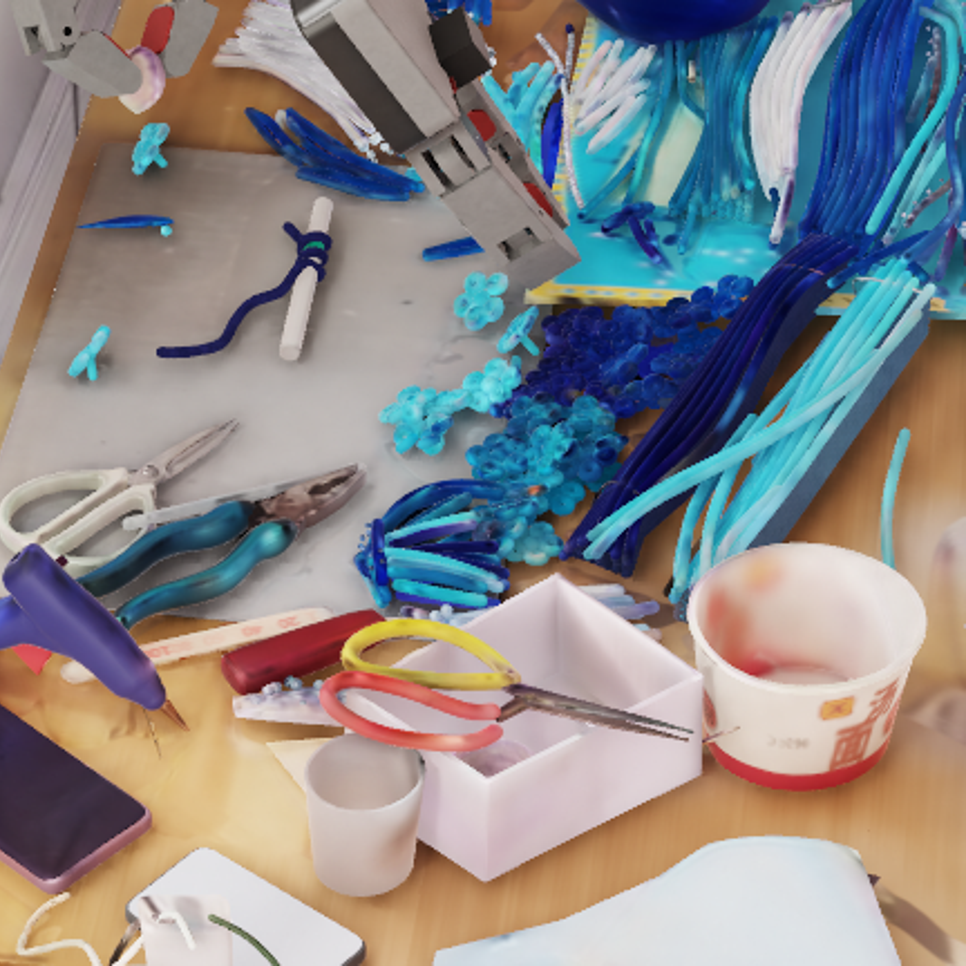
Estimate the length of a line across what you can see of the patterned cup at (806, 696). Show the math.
Real span ≈ 13.4 cm
Opposite edges: (806, 543), (806, 791)
Span in pixels = 791 − 543 = 248 px
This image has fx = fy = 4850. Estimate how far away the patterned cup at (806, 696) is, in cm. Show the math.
Depth = focal length × real span / span in pixels = 4850 × 13.4 / 248 = 262.1 cm
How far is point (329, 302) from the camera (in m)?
2.89
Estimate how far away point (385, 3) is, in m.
2.69
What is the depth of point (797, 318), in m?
2.82
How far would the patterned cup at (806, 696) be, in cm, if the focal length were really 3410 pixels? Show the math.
Depth = focal length × real span / span in pixels = 3410 × 13.4 / 248 = 184.2 cm
